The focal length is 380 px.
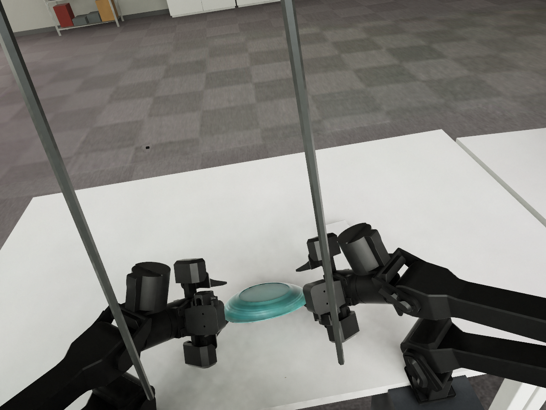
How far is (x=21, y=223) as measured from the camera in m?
1.165

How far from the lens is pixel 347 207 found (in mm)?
1048

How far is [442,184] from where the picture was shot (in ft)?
3.541

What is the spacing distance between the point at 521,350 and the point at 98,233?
101.3 centimetres

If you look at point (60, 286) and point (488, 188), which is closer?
point (60, 286)

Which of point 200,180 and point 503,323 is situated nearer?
point 503,323

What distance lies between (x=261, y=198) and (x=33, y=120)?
3.109 feet

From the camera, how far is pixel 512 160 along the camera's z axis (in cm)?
111.0

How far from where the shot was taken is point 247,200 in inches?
44.33

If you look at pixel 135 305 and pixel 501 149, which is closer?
pixel 135 305

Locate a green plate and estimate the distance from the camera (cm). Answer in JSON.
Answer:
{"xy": [278, 303], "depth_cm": 71.0}

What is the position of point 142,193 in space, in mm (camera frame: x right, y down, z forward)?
(-415, -36, 1216)

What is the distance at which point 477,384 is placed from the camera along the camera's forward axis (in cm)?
137.1

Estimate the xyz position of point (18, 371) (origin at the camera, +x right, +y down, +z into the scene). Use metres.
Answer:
(-0.511, 0.333, 0.767)

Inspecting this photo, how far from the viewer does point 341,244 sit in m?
0.576

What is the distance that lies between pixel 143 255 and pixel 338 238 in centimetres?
59.4

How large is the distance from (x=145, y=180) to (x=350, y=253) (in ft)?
2.963

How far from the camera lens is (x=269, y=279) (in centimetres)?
88.0
